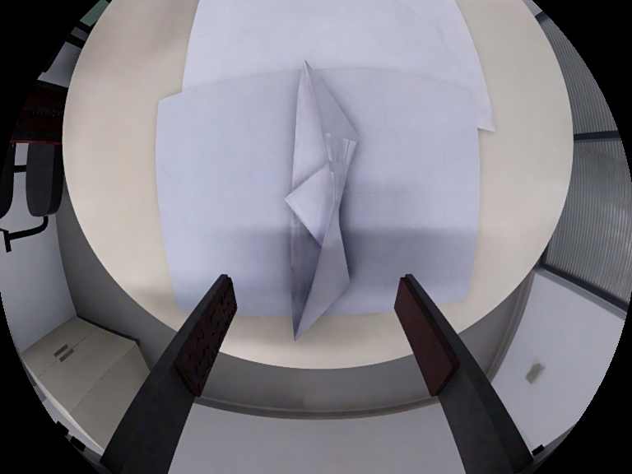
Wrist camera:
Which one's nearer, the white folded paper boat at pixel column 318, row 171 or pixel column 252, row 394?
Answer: The white folded paper boat at pixel column 318, row 171.
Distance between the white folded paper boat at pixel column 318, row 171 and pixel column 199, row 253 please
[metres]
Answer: About 0.120 m.
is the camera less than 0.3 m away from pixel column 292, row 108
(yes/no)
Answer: Yes.
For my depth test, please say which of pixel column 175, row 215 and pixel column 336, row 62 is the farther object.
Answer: Pixel column 175, row 215.
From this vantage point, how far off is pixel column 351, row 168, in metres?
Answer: About 0.157 m.
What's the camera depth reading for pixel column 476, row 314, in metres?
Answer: About 0.188 m.
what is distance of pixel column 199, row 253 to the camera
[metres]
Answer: About 0.172 m.
